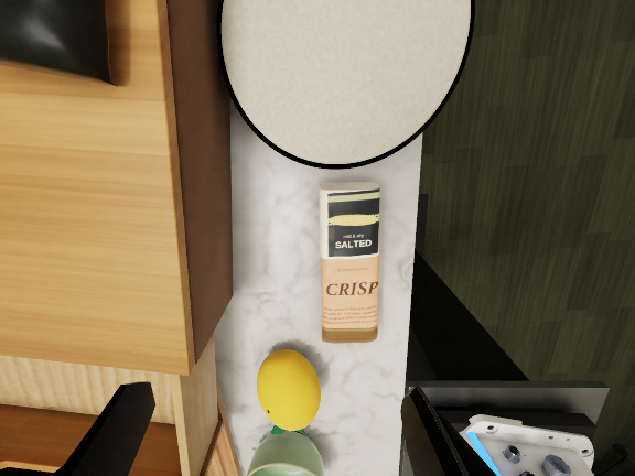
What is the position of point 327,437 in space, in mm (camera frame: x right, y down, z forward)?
(13, 305, 428)

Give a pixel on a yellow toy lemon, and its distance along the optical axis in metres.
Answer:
(300, 399), 0.324 metres

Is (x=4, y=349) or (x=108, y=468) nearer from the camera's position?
(x=108, y=468)

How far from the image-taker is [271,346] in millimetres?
370

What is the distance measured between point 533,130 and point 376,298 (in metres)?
1.210

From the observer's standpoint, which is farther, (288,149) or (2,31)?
(288,149)

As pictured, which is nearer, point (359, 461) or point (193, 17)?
point (193, 17)

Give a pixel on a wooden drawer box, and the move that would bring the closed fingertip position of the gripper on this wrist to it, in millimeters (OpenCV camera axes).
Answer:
(198, 45), offset (-69, -188, 82)

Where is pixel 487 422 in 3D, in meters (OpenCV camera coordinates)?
(0.223, 0.246, 0.393)

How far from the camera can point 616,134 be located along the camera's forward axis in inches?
45.09

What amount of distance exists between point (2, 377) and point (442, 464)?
1.842 feet

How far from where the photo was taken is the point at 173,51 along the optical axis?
0.158 metres

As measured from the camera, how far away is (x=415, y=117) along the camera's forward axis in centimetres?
23.0

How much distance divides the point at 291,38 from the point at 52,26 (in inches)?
5.85

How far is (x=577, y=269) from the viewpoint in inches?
52.53

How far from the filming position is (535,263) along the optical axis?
132.4 cm

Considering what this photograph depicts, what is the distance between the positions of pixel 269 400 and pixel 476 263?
1.260m

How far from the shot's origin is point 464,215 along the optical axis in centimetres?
124.5

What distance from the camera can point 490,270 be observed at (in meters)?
1.334
